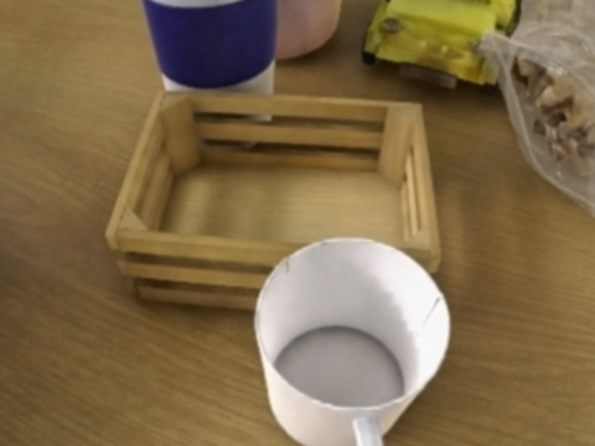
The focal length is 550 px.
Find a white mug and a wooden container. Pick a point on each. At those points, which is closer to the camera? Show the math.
White mug: at (320, 389), depth ~ 24.6 cm
Wooden container: at (279, 212), depth ~ 32.9 cm
Comparison: 24.6 < 32.9
Closer to the camera: white mug
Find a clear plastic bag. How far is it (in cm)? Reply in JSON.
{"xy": [565, 106], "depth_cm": 28.0}
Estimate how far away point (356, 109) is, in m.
0.313
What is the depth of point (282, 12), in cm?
39.4
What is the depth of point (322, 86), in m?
0.418
